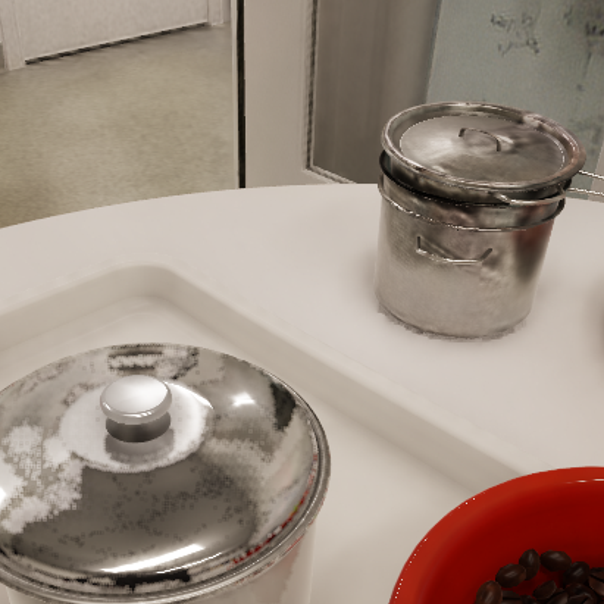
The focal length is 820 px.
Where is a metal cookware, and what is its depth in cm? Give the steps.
Location: (554, 131)
Edge pixels: (382, 134), (578, 156)
Size in the image = sqrt((578 - 382)^2 + (156 - 134)^2) = 197 px
Physical size ≈ 9.5 cm
Distance = focal length * physical size / size in the image = 820 * 9.5 / 197 = 39.5 cm
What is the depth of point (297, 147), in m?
1.60
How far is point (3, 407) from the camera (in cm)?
20.6
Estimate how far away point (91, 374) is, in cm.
21.5
